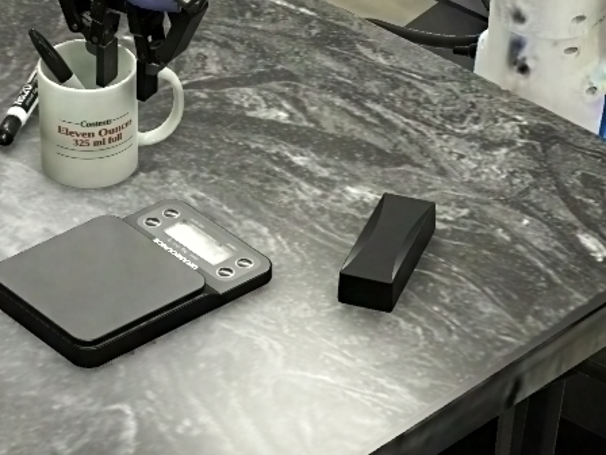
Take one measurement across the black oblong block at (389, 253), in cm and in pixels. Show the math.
Physical size ≈ 5.1 cm
Opposite edges: (358, 237), (415, 267)
Apparent size = √((415 − 358)² + (267 − 237)²) = 64 px
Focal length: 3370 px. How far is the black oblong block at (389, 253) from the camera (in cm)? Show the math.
Distance from the camera = focal length × physical size ÷ apparent size = 3370 × 5.1 ÷ 64 = 268.5 cm
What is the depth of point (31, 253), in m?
2.62
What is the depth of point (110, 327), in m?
2.54
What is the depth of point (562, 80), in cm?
303.4
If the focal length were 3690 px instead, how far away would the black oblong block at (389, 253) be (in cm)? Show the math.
Distance from the camera = focal length × physical size ÷ apparent size = 3690 × 5.1 ÷ 64 = 294.0 cm
